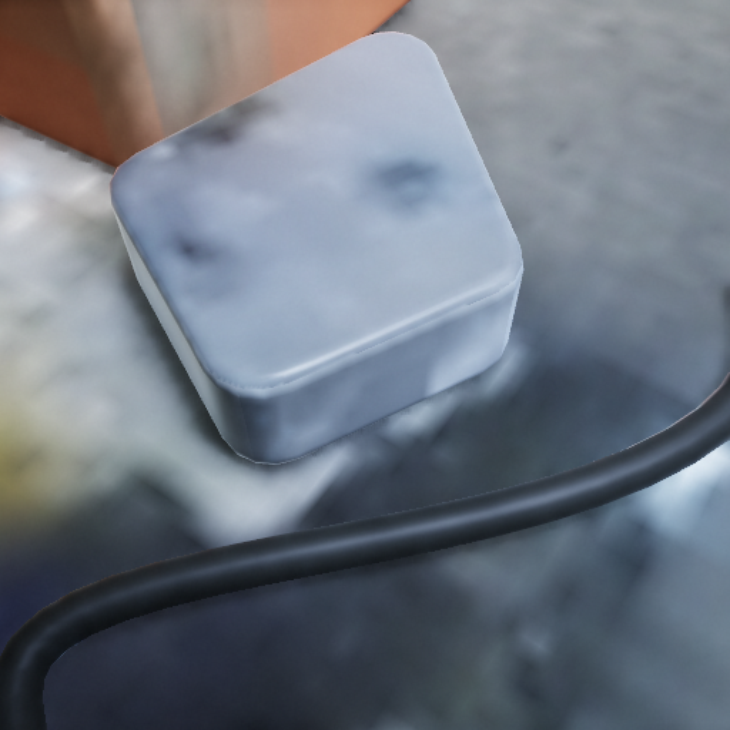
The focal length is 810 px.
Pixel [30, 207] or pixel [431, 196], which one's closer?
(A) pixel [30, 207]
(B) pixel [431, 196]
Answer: (B)
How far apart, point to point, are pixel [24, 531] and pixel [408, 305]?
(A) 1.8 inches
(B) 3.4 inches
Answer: (B)
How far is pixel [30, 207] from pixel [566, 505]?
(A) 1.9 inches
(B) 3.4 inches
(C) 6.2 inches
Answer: (C)
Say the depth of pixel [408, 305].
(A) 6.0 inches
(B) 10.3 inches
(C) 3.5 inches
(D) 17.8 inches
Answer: (A)
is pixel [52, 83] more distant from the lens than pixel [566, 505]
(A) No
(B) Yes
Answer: (B)
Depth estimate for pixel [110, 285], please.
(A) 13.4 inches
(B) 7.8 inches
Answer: (B)
